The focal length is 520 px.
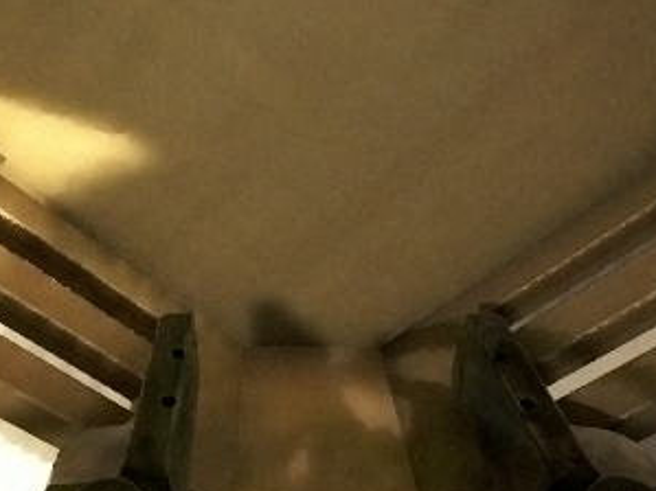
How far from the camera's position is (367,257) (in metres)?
0.142

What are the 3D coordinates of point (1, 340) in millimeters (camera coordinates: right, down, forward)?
(-63, 18, 91)

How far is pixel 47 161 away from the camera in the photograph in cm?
11.5

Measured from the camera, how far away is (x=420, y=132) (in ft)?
0.405

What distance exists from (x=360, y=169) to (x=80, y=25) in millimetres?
72

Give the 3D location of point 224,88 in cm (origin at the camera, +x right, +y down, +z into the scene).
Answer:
(-2.4, -3.6, 11.1)

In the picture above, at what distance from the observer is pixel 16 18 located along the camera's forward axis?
0.317 feet

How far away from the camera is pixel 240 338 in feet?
0.505

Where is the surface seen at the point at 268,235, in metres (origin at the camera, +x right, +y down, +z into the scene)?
(-0.017, -0.003, 0.135)

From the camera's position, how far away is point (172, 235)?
13.1 centimetres

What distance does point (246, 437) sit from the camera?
130 mm

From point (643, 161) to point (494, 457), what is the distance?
80 mm

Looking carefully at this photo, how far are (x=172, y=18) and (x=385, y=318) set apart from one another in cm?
10.0

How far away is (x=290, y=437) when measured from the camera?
5.20 inches

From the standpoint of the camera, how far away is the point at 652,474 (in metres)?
0.091
